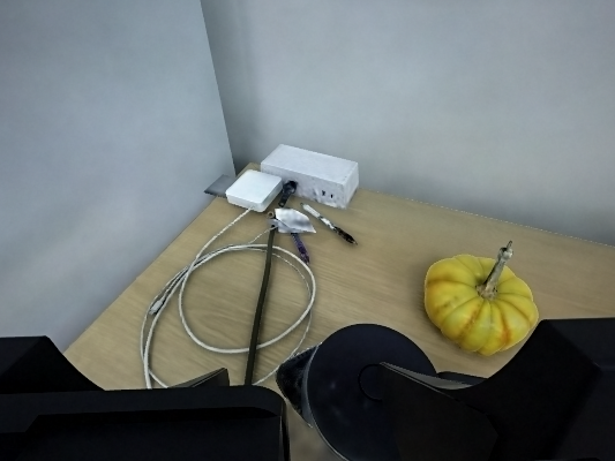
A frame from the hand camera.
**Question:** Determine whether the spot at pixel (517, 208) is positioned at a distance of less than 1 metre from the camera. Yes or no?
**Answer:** yes

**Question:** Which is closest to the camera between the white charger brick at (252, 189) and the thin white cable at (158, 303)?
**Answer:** the thin white cable

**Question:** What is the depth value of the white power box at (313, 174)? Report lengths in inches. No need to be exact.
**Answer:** 21 inches

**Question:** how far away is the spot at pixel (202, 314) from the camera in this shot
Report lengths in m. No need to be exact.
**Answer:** 0.41 metres

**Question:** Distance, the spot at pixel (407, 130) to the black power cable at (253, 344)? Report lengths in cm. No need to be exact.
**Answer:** 48 centimetres

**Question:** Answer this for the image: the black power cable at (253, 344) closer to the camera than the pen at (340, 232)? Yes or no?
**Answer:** yes

